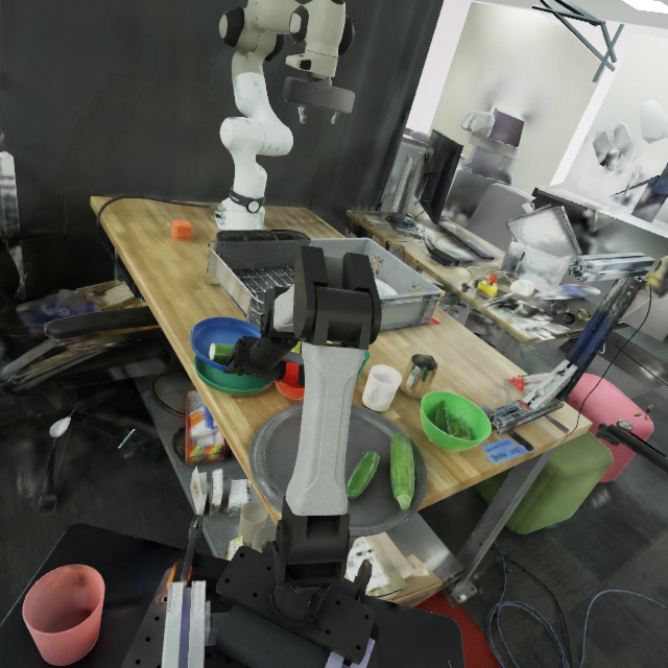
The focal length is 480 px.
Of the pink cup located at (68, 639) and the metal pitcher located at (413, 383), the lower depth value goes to the pink cup.
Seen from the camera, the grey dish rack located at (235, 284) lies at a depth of 123.3 centimetres.
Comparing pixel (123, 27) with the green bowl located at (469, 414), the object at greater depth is pixel (123, 27).
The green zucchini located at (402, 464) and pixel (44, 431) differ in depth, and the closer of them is the green zucchini located at (402, 464).
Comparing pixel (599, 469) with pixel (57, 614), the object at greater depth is pixel (599, 469).
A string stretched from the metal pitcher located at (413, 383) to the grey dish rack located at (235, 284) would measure 51.1 centimetres.
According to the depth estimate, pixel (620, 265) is 97.1 centimetres from the camera.
